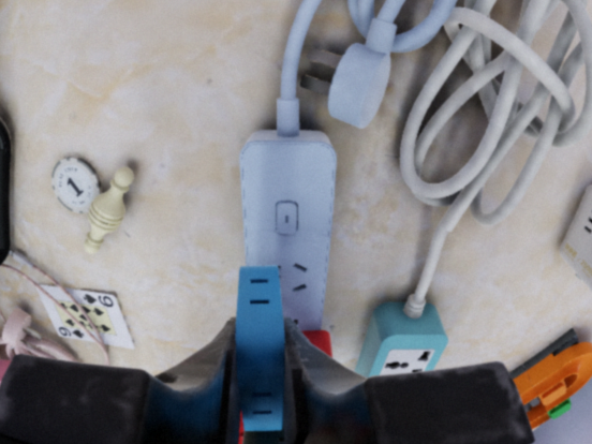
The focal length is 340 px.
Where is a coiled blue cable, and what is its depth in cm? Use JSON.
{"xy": [352, 74], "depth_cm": 11.9}
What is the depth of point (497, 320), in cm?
22.2
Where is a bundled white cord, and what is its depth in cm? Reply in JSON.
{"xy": [538, 0], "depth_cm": 7.1}
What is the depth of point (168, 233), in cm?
20.8
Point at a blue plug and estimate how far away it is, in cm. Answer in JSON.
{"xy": [265, 292], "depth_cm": 12.5}
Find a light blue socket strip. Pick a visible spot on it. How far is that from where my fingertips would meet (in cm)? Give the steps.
Where the fingertips would meet: pixel (260, 314), depth ≈ 14.2 cm
Light blue socket strip: pixel (278, 188), depth ≈ 15.5 cm
Forward = object depth − fingertip depth = 15.5 − 14.2 = 1.3 cm
Right of the fingertips ≈ 0.8 cm
Down from the fingertips ≈ -5.6 cm
Total distance = √(forward² + right² + down²) = √(1.3² + 0.8² + (-5.6)²) = 5.8 cm
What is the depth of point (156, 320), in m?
0.252
